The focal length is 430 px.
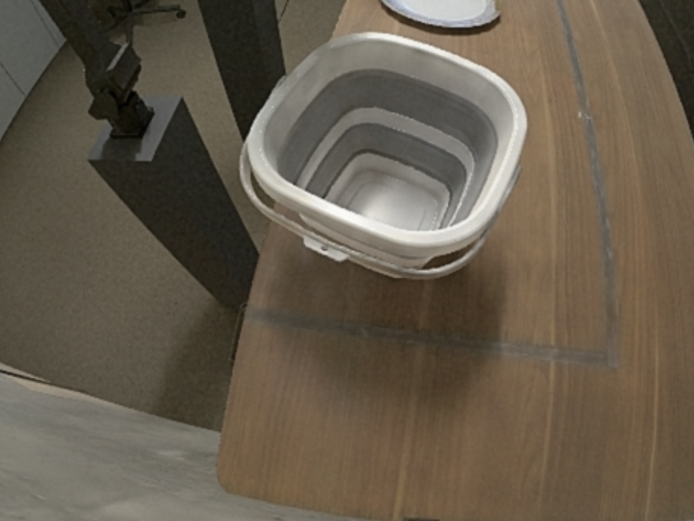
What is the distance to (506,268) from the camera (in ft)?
1.745

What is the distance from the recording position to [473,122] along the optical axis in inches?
17.68

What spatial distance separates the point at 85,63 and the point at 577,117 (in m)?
0.782

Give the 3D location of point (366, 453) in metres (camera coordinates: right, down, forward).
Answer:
(0.019, 0.218, 0.449)

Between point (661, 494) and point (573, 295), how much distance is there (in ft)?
1.030

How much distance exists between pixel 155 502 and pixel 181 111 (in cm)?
60.8

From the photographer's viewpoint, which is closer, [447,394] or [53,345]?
[447,394]

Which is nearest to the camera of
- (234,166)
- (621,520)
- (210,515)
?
(210,515)

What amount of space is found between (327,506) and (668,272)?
592 millimetres

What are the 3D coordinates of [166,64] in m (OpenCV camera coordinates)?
(-0.958, -1.025, 1.947)

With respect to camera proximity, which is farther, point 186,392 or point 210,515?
point 186,392

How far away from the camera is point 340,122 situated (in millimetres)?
498

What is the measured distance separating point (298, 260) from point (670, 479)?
59.5cm

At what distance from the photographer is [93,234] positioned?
1572 mm

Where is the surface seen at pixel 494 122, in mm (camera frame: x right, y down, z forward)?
(153, -150, 419)

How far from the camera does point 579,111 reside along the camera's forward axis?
644 mm

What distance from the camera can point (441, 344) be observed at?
1.628 feet

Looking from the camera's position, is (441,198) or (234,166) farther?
(234,166)

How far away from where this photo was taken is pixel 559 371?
18.73 inches

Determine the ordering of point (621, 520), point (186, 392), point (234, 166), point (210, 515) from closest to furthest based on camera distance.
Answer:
point (210, 515) < point (621, 520) < point (186, 392) < point (234, 166)

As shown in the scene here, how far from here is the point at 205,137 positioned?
1.729 meters

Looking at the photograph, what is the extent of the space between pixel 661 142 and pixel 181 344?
4.851 ft

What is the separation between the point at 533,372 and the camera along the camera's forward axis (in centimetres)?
47.7
